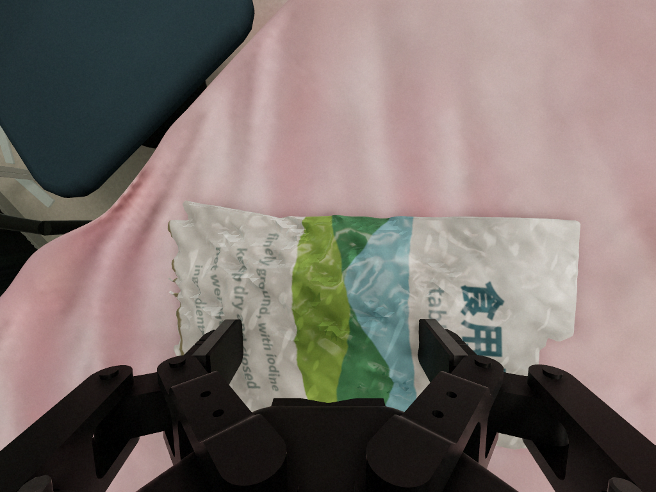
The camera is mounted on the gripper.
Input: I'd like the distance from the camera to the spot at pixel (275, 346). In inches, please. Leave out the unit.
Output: 5.6
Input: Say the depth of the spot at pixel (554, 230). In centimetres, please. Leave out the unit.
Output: 14.7
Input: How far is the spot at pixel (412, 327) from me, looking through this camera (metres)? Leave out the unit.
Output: 0.140
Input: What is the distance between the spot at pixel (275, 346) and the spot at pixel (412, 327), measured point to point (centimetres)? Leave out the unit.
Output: 6.7
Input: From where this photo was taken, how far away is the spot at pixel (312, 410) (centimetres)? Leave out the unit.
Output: 7.6
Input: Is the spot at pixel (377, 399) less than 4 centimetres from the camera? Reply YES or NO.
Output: NO
